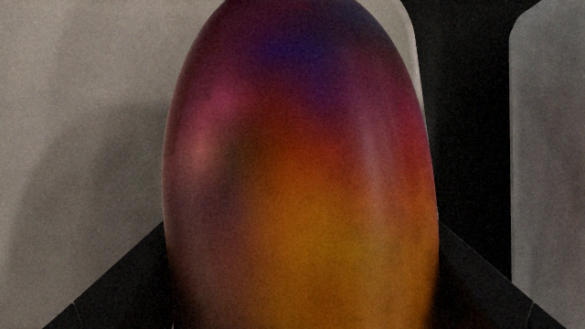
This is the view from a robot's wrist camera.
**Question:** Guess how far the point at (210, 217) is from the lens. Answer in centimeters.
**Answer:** 9.7 cm.

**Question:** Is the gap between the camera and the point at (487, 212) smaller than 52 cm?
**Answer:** Yes.

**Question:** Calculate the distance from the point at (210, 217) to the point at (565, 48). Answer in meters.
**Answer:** 0.152 m.

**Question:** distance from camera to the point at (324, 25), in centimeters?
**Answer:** 10.6 cm.

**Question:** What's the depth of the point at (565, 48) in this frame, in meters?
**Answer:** 0.183 m.

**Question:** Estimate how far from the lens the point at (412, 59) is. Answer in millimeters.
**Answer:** 211 mm.

